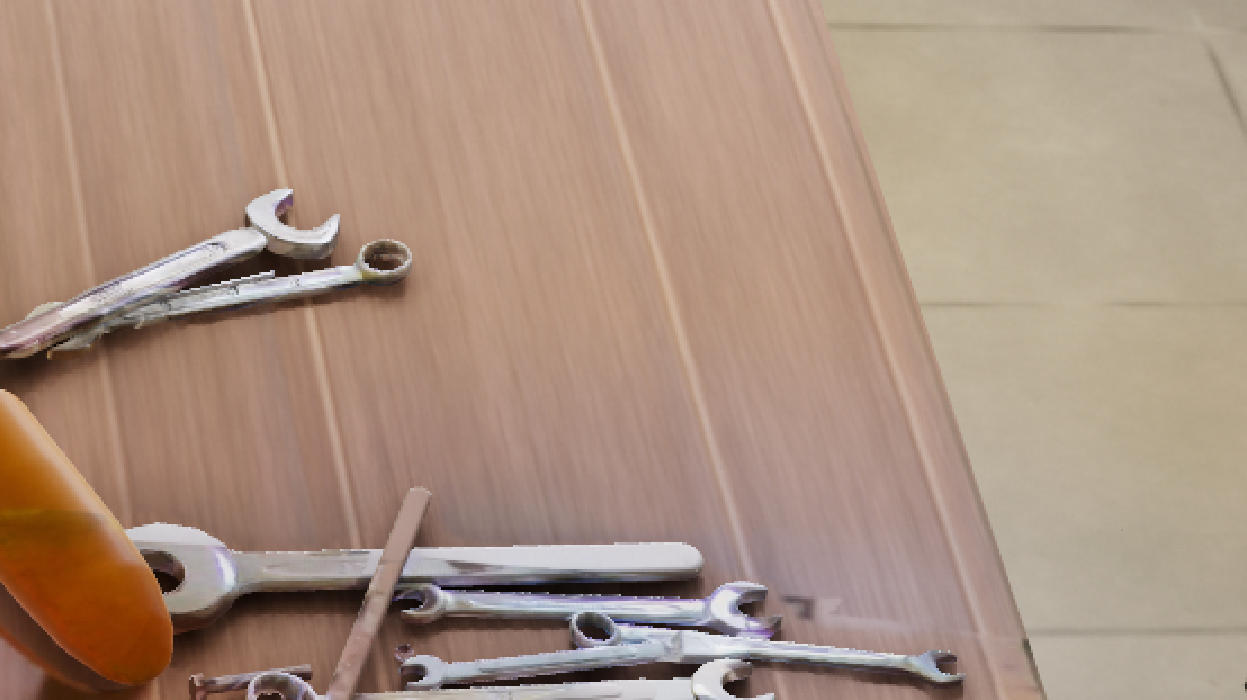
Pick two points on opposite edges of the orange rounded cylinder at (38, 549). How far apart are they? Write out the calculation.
Real span ≈ 4.7 cm
Edge pixels: (0, 581), (100, 499)
Span in the image = √((100 - 0)² + (581 - 499)²) = 129 px
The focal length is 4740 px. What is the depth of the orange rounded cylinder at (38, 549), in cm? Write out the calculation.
Depth = focal length × real span / span in the image = 4740 × 4.7 / 129 = 172.7 cm
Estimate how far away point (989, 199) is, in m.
3.110
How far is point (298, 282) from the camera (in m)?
1.901
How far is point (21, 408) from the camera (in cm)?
175.5
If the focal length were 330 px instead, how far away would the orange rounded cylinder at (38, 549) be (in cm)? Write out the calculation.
Depth = focal length × real span / span in the image = 330 × 4.7 / 129 = 12.0 cm
